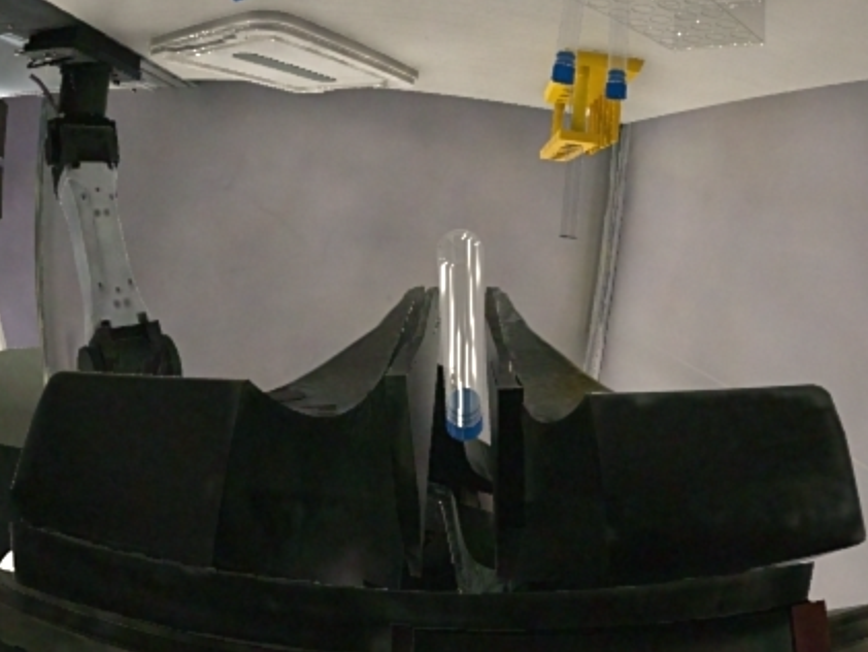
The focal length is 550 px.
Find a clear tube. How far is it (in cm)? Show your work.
Pixel: (572, 217)
Endpoints: (568, 236), (575, 144)
Apparent span = √((575 - 568)² + (236 - 144)²) = 92 px
Physical span ≈ 9.5 cm
Distance = focal length × physical span / apparent span = 550 × 9.5 / 92 = 56.8 cm
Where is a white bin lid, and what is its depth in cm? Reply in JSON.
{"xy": [297, 58], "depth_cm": 53.2}
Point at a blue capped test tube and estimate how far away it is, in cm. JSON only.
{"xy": [458, 265], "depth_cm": 12.6}
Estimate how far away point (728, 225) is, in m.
0.649
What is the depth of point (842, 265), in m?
0.454
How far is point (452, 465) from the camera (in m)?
0.256
